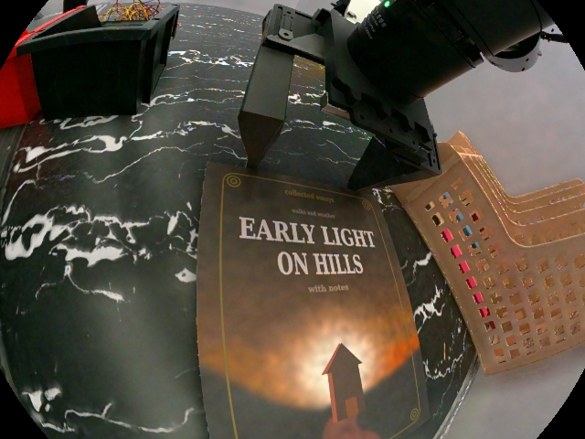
The black bin @ (x=88, y=68) is at a depth of 9.0 cm.
When the point at (x=111, y=293) and the point at (x=105, y=118) are compared by distance to the camera, the closer is the point at (x=111, y=293).
From the lens, the peach file organizer @ (x=467, y=176) is about 17.3 cm away.
The distance between the lens and the brown rectangular slab @ (x=269, y=263) is 12.5 cm.
